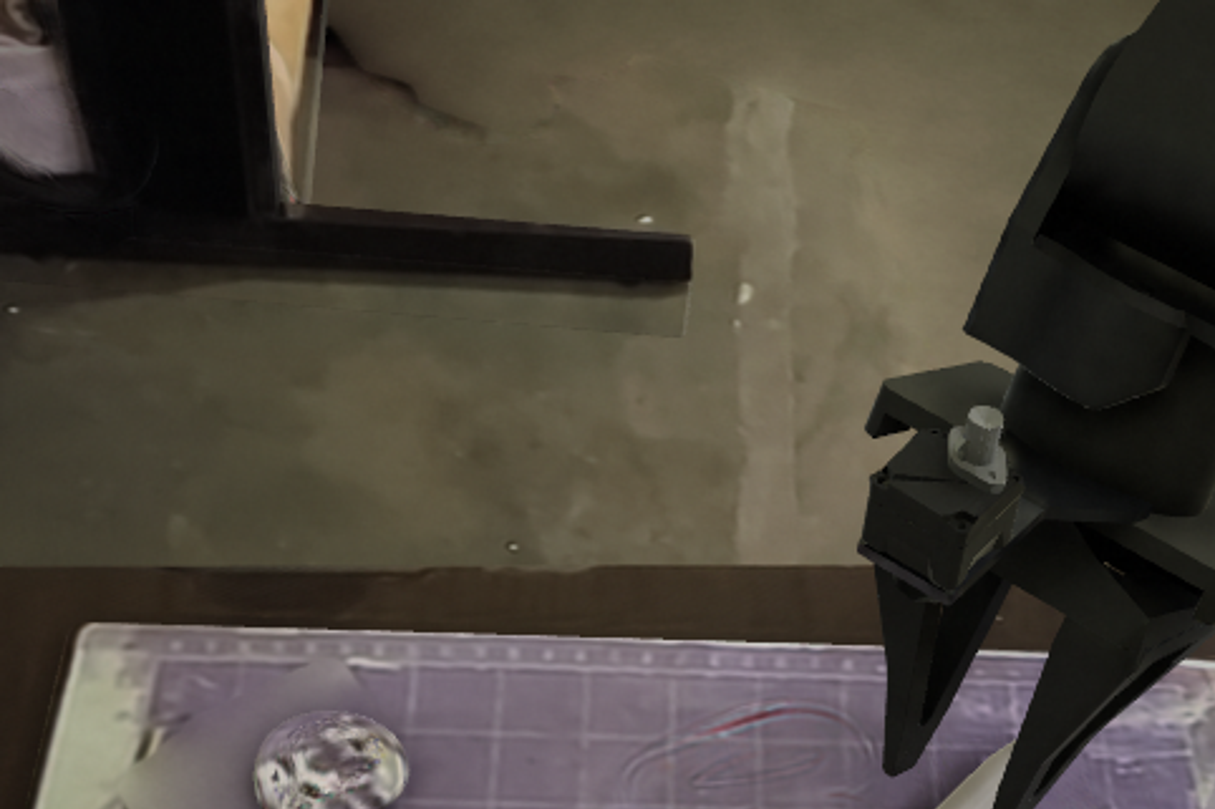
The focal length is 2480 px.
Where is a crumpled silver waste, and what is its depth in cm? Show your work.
Pixel: (336, 777)
Edge pixels: (259, 804), (395, 736)
Apparent span = sqrt((395 - 259)^2 + (804 - 736)^2) = 152 px
Real span ≈ 4.2 cm
Distance = focal length * real span / apparent span = 2480 * 4.2 / 152 = 68.5 cm
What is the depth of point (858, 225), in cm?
213.3
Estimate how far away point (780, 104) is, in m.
2.25
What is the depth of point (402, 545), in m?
1.82
